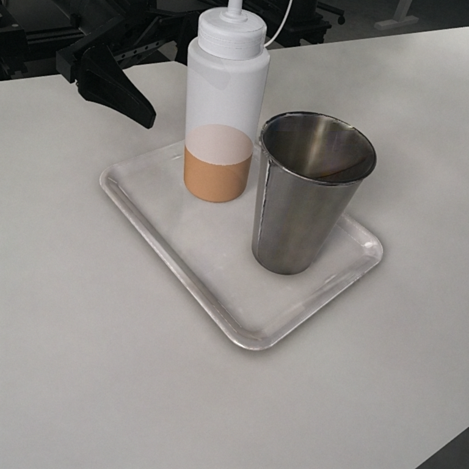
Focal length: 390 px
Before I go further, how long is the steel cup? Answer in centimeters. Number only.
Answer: 13.1
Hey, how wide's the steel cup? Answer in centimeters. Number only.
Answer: 7.4
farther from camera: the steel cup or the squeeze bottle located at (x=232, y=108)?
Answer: squeeze bottle
